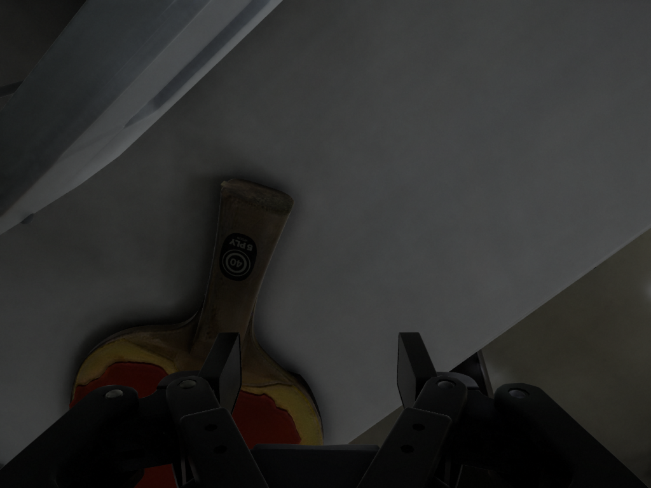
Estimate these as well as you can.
Q: Give the lateral move that would center the gripper on pixel (293, 100). Use inches.
A: left 0.5
Q: is it lined up with pixel (275, 49) within 2 inches or not
A: No
Q: What about pixel (405, 100), within 10 inches of the jaw tips?
A: Yes
Q: Tell me the distance from the viewpoint to pixel (275, 49). Use inches.
A: 8.8
Q: How far forward must the end effector still travel before its fingertips draw even with pixel (293, 100) in inches?
A: 2.2
